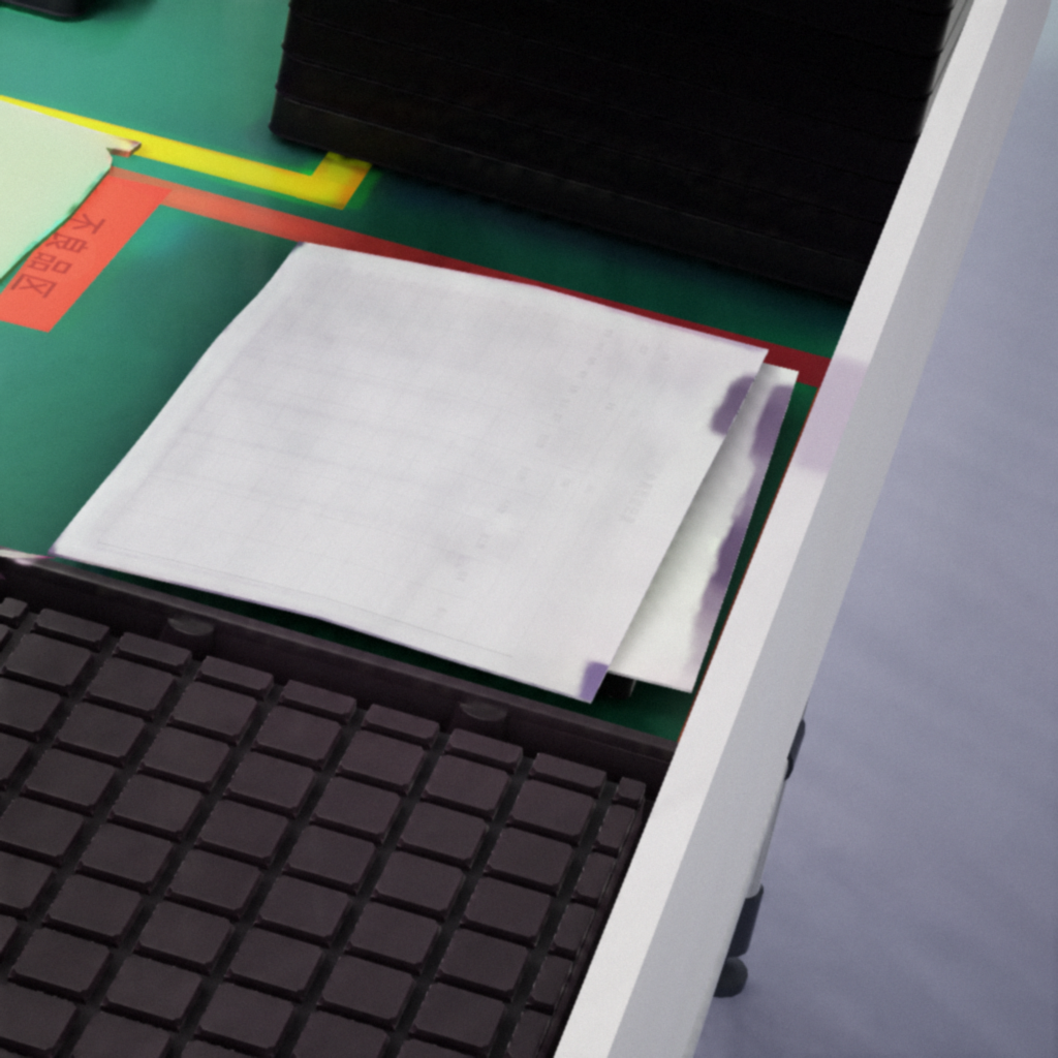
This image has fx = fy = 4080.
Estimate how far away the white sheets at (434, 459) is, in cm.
163.2
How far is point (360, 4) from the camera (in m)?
1.826
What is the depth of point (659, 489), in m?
1.607
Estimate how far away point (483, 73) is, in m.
1.826
